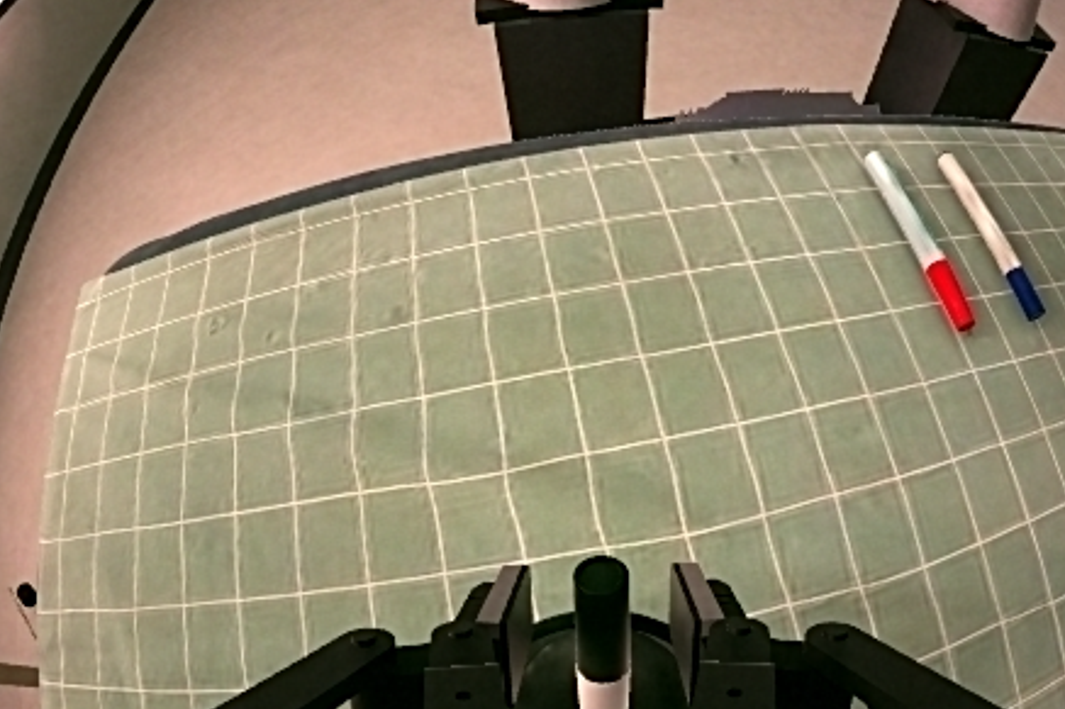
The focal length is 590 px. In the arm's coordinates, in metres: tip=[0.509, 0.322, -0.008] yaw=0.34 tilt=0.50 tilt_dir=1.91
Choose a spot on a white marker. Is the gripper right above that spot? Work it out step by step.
White marker: at (605, 705)
Going straight down, the gripper lands at: (600, 607)
Error right in the picture ≈ 0.000 m
Error up in the picture ≈ -0.030 m
Picture right, in the arm's axes = (cos(yaw), sin(yaw)) = (cos(0.34), sin(0.34)) = (0.943, 0.333)
Picture up, in the arm's axes = (-sin(yaw), cos(yaw)) = (-0.333, 0.943)
Move = error right × picture right + error up × picture up = 0.000 × (0.943, 0.333) + (-0.030) × (-0.333, 0.943) = (0.010, -0.028) m
Goal = tip + move = (0.509, 0.322) + (0.010, -0.028) = (0.519, 0.294) m
Distance to move = √(0.010² + (-0.028)²) = 0.030 m
Lined up (within 0.02 m)? 0.030 ≥ 0.02, so no
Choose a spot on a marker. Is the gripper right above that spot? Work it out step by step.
Marker: at (900, 205)
Going straight down, the gripper lands at: (600, 607)
Error right in the picture ≈ 0.199 m
Error up in the picture ≈ 0.236 m
Picture right, in the arm's axes = (cos(yaw), sin(yaw)) = (cos(0.34), sin(0.34)) = (0.943, 0.333)
Picture up, in the arm's axes = (-sin(yaw), cos(yaw)) = (-0.333, 0.943)
Move = error right × picture right + error up × picture up = 0.199 × (0.943, 0.333) + 0.236 × (-0.333, 0.943) = (0.109, 0.289) m
Goal = tip + move = (0.509, 0.322) + (0.109, 0.289) = (0.618, 0.611) m
Distance to move = √(0.109² + 0.289²) = 0.309 m
Lined up (within 0.02 m)? 0.309 ≥ 0.02, so no
